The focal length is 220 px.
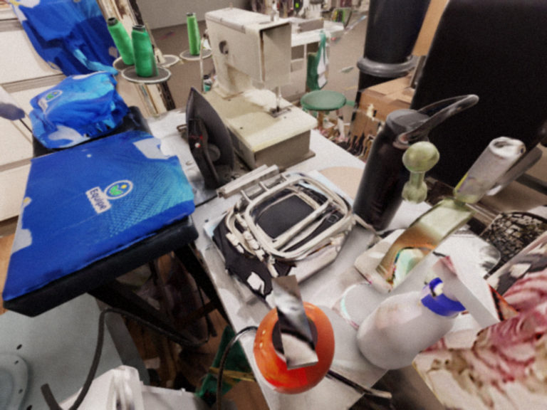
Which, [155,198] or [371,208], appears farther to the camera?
[155,198]

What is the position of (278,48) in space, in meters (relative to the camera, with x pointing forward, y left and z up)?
(0.467, -0.010, 0.328)

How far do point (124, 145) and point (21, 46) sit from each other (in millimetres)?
1019

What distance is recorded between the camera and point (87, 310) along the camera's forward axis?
70.9 centimetres

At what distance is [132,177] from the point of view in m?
0.50

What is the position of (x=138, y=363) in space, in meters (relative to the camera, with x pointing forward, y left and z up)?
(0.690, 0.417, -0.489)

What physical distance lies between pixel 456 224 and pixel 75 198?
2.176 ft

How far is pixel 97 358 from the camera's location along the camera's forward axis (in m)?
0.26

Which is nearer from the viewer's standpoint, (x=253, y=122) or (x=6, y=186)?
(x=253, y=122)

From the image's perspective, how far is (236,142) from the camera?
0.62 metres

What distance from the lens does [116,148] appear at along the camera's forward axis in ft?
1.92

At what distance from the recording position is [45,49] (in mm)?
1034

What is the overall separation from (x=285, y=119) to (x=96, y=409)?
59.3 cm

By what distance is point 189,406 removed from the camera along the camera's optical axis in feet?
1.39

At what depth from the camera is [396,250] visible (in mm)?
314

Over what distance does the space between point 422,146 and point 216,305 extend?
0.76m

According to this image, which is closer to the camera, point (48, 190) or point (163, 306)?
point (48, 190)
